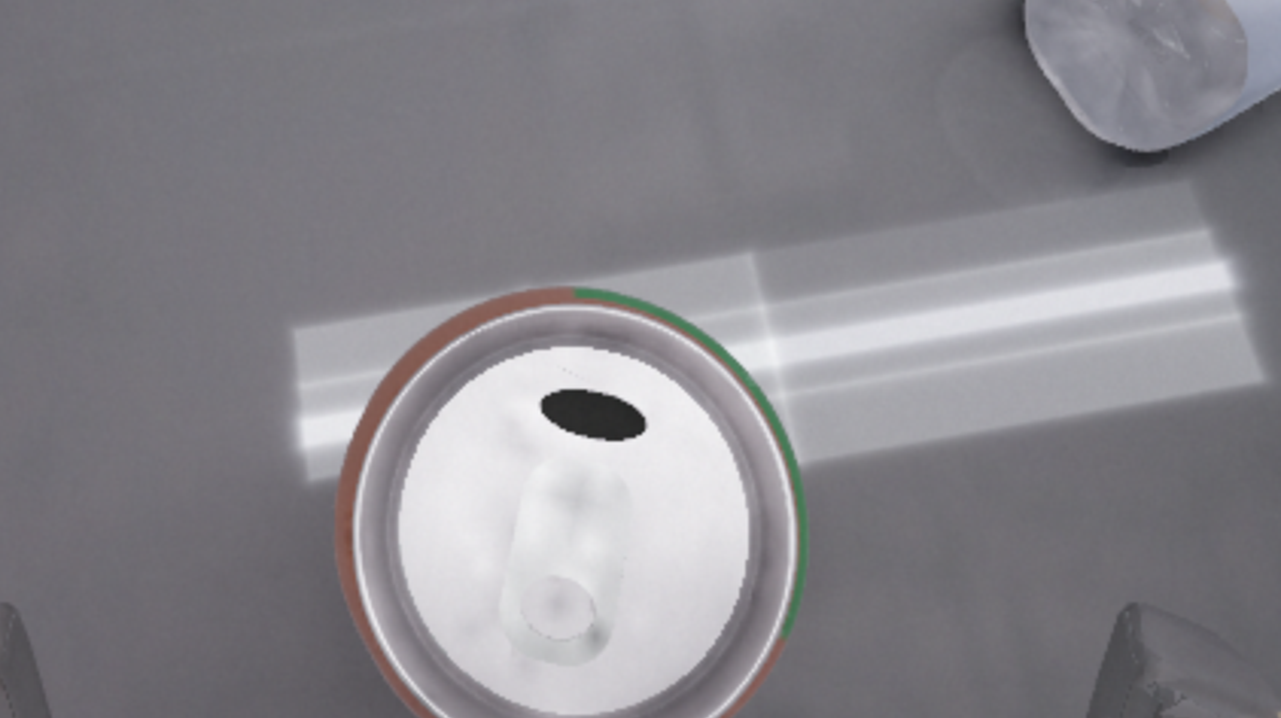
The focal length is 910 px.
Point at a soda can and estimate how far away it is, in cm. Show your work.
Position in the image: (634, 564)
Edges: (335, 511), (809, 511)
Span in pixels = 809 − 335 = 474 px
Actual span ≈ 6.2 cm
Depth = focal length × actual span ÷ span in pixels = 910 × 6.2 ÷ 474 = 11.9 cm
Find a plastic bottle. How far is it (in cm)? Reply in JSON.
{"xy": [1163, 44], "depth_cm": 22.0}
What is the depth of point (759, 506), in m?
0.117
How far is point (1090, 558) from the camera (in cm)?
22.4
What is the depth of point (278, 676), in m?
0.219
